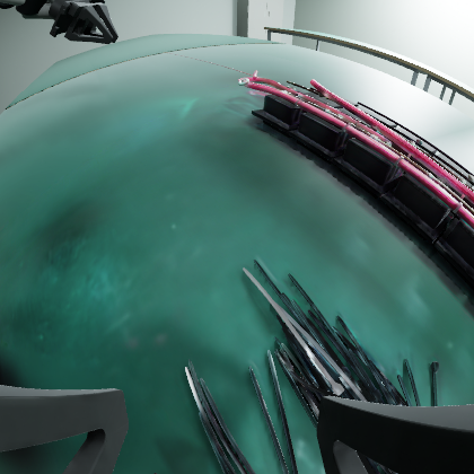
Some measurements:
the long black strip at 352,147 lateral side vs the fingertips	right
tool-frame planar TCP move to the surface at 75,268 (m)	left by 0.09; up by 0.04
gripper tip distance to the surface at 431,208 (m)	0.17
sideways offset of the surface at 442,331 from fingertips (m)	right by 0.12
Own-frame vertical gripper shift toward the long black strip at 352,147	up
